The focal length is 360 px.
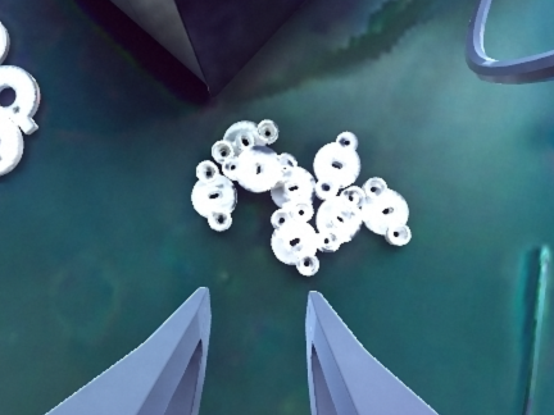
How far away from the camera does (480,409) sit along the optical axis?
143mm

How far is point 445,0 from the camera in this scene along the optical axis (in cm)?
15.9

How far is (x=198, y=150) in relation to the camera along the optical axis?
150 mm

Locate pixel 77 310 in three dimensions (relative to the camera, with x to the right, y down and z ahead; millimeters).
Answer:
(-82, 42, 142)

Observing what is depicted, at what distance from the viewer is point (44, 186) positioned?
146 mm

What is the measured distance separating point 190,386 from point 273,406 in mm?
62

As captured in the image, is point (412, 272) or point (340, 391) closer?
point (340, 391)

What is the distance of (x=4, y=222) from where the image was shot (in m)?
0.144

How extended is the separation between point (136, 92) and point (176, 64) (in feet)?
0.068

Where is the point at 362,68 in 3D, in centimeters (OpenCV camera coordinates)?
(3.5, -5.9, 15.5)

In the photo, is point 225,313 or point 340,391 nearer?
point 340,391

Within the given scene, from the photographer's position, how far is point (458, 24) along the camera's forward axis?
6.21 inches

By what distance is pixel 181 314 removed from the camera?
0.087 meters

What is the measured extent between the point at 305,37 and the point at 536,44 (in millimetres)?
96

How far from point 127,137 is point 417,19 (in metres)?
0.133

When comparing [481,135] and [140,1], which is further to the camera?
[481,135]

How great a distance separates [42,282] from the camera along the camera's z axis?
14.3cm
